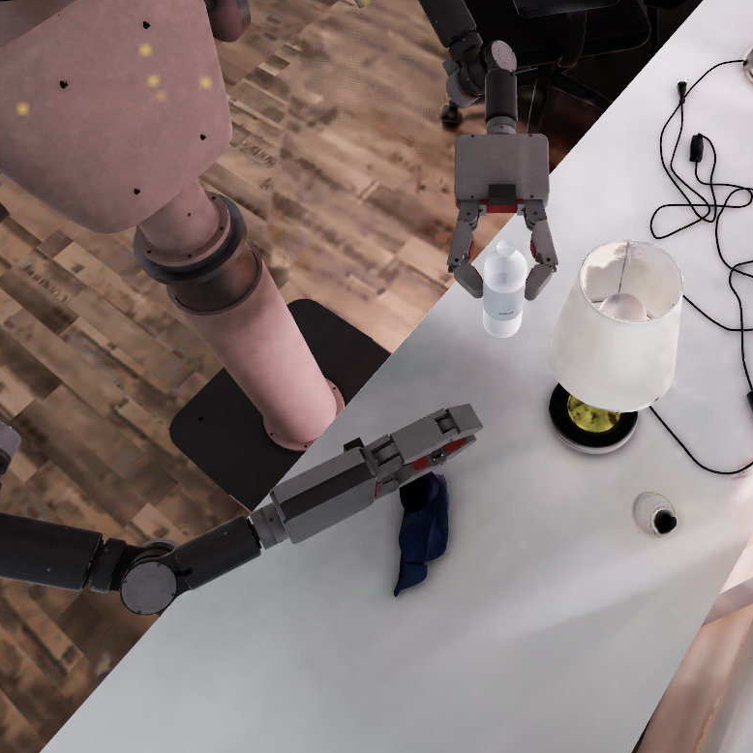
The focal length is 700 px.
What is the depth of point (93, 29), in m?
0.661
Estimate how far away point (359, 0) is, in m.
1.158
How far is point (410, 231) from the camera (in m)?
2.210
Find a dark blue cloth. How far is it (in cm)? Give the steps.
Pixel: (430, 489)
Edge pixels: (399, 533), (448, 535)
Span in the image = sqrt((448 - 399)^2 + (535 - 533)^2) = 49 px
Actual span: about 6.8 cm
Distance from the camera = focal length * actual span / span in the image = 700 * 6.8 / 49 = 97.1 cm
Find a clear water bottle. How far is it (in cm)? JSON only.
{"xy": [501, 320], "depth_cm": 104.8}
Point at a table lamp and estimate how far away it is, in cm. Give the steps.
Pixel: (610, 376)
Edge pixels: (548, 339), (676, 353)
Span in the image = sqrt((676 - 548)^2 + (353 - 339)^2) = 129 px
Actual span: about 15.7 cm
Distance from the camera = focal length * actual span / span in the image = 700 * 15.7 / 129 = 85.2 cm
